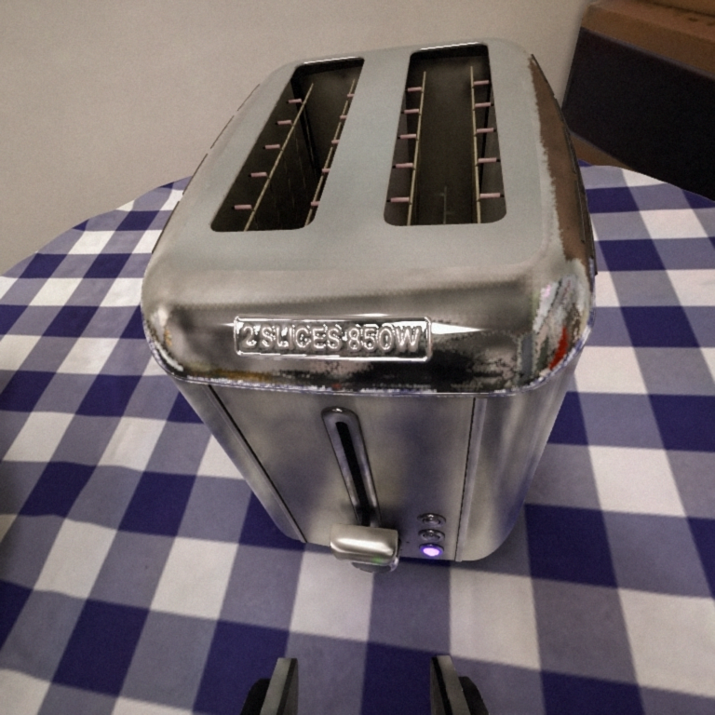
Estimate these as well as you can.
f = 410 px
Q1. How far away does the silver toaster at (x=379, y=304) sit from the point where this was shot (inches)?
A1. Roughly 4.2 in from the viewpoint.

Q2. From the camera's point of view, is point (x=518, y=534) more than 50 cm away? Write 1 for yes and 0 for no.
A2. 0

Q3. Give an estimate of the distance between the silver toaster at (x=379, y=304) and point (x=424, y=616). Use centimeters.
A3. My estimate is 19.2 cm.

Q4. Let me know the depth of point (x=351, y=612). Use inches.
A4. Point (x=351, y=612) sits about 8.9 in away.

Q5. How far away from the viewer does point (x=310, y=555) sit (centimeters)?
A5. About 24.6 cm from the camera.

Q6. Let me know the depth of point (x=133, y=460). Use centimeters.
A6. It's roughly 30.3 cm from the lens.

